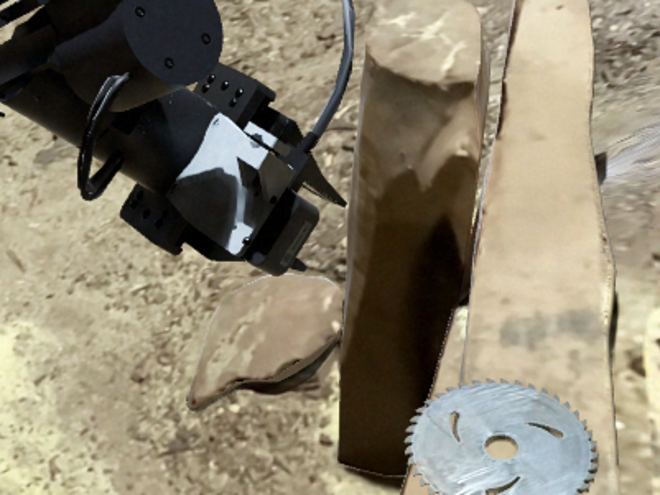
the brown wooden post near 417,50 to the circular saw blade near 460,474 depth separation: 0.338 m
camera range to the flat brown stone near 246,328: 1.540 m
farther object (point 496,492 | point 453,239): point 453,239
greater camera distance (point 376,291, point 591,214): point 376,291
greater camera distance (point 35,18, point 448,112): point 448,112
